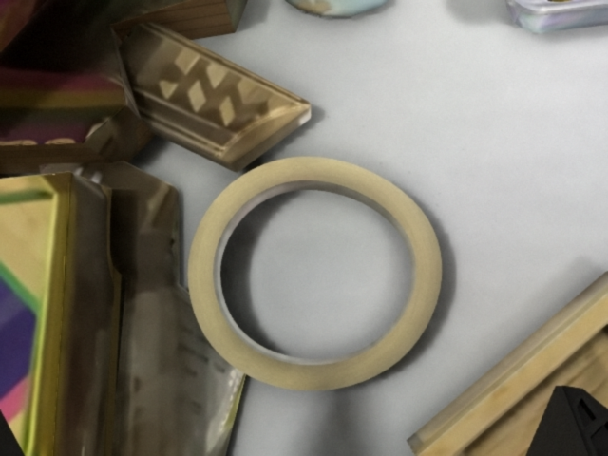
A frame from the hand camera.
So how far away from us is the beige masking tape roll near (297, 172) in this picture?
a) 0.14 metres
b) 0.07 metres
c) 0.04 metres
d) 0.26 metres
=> d) 0.26 metres
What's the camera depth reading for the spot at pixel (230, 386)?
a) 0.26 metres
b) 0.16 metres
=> a) 0.26 metres
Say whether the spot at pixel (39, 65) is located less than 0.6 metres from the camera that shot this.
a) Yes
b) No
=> a) Yes
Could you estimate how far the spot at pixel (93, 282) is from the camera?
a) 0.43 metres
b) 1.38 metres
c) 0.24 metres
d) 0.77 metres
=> c) 0.24 metres
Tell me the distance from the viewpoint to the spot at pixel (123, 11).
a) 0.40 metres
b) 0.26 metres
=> b) 0.26 metres
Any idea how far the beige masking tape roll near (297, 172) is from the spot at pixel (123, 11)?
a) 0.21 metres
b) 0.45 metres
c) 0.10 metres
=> c) 0.10 metres
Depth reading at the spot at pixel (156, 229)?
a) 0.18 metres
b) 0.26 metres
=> b) 0.26 metres
